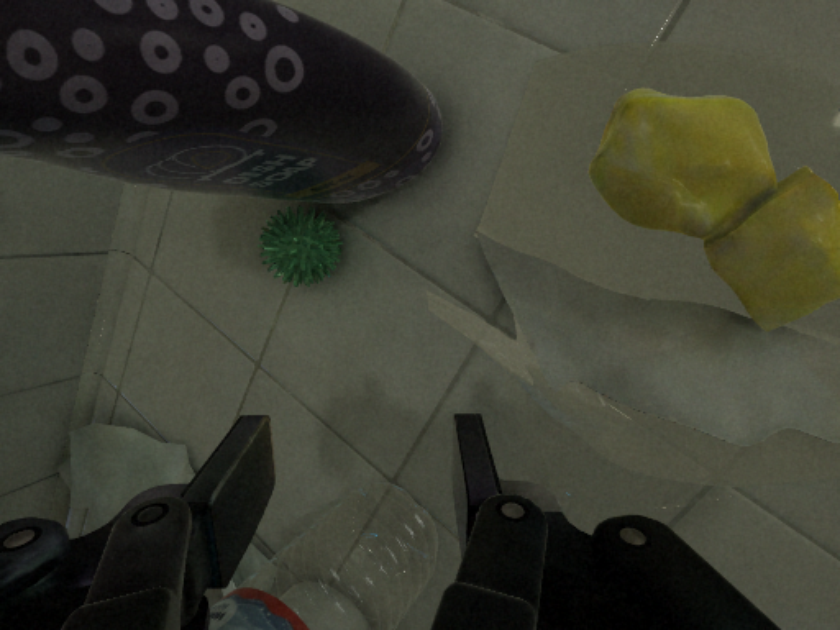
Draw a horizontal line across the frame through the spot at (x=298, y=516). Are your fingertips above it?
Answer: yes
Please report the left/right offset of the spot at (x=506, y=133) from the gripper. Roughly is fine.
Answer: 2 in to the right
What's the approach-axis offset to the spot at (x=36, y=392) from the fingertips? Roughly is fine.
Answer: around 8 in
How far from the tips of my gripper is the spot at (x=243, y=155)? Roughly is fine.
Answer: around 4 in
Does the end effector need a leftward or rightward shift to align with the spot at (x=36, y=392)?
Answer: left
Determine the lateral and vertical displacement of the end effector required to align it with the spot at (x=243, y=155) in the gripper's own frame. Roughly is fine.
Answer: 2 in to the left, then 3 in up
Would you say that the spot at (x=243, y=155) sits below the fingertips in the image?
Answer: no
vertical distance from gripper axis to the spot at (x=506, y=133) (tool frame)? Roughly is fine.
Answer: 3 in up
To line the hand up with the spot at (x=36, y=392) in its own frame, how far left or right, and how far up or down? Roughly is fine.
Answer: 11 in to the left, then 3 in down
